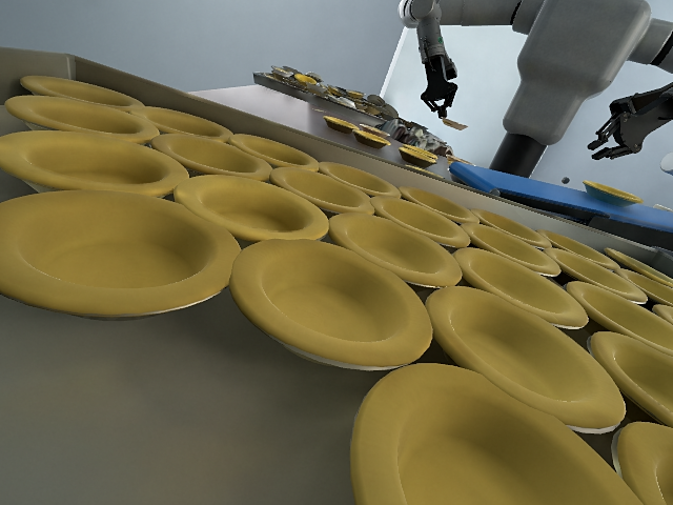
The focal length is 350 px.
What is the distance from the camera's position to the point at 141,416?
0.273 feet

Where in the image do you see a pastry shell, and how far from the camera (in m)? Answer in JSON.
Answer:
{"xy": [61, 116], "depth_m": 0.224}

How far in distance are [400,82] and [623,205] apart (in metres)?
1.65

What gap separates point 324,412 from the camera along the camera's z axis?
10.1cm

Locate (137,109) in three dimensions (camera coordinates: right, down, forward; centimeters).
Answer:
(-14.9, -10.7, 26.5)

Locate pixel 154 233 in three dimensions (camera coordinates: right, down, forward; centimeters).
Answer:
(-7.3, -0.8, 14.1)

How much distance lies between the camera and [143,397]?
0.09 m

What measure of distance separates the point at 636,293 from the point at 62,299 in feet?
1.10

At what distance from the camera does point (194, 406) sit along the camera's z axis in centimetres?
9.0

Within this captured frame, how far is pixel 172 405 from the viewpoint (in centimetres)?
8.8

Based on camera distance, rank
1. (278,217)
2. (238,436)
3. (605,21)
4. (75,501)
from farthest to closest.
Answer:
(605,21), (278,217), (238,436), (75,501)

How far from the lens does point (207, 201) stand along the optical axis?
0.588 ft

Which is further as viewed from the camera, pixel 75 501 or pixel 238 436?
pixel 238 436

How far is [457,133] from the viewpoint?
2.01 m

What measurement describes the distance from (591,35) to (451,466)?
1.23 m

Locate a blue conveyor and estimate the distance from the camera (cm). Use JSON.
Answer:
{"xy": [487, 183], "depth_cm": 41.5}

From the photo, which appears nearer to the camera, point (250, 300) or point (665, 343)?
point (250, 300)

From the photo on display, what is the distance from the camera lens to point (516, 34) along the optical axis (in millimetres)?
1817
